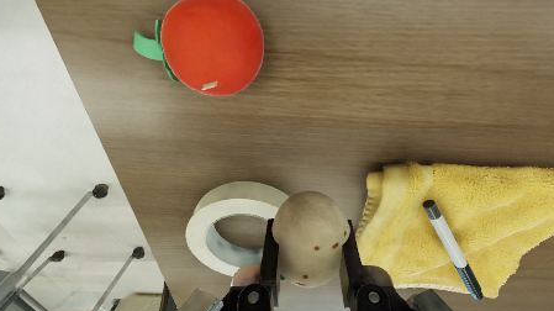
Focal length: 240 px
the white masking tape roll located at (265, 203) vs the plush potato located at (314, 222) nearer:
The plush potato.
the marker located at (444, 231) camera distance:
18.8 centimetres.
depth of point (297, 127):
19.1 centimetres.
